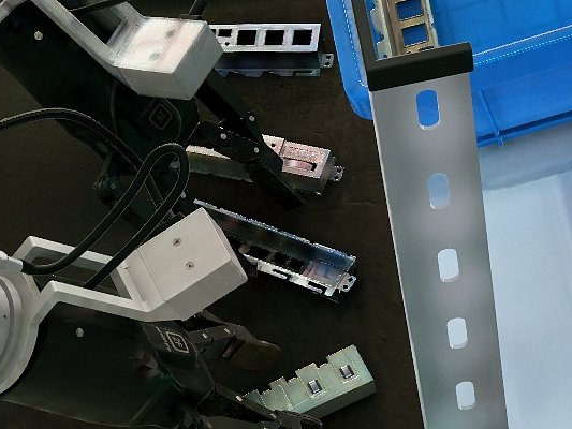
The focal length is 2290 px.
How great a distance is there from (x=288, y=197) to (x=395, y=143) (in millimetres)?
709

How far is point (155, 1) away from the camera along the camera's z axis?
171.9 cm

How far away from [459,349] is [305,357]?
1.837 ft

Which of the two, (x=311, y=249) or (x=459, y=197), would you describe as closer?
(x=459, y=197)

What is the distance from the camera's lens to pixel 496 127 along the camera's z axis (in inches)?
48.64

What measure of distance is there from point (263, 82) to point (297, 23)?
6.0cm

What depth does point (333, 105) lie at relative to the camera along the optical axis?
64.23 inches

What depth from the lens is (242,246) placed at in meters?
1.56

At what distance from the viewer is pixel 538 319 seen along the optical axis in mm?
1177

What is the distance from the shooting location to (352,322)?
151.6cm

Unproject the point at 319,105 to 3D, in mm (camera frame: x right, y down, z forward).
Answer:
(24, -78, 1633)

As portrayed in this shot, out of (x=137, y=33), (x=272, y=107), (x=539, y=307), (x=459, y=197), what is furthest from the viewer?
(x=272, y=107)

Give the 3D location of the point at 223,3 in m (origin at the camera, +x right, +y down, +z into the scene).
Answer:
(-0.046, -0.157, 1.707)

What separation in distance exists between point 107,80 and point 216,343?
18.0 centimetres

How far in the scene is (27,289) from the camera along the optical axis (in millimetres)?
1274

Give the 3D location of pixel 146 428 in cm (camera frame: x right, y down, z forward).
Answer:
(-9.1, 14.0, 149.0)

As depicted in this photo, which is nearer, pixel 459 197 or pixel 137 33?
pixel 459 197

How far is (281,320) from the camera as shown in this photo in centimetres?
152.6

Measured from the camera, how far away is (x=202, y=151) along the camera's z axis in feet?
5.24

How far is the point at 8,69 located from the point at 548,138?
0.39m

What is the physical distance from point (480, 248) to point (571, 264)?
0.30m

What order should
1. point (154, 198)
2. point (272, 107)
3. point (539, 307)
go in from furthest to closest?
point (272, 107) > point (154, 198) > point (539, 307)
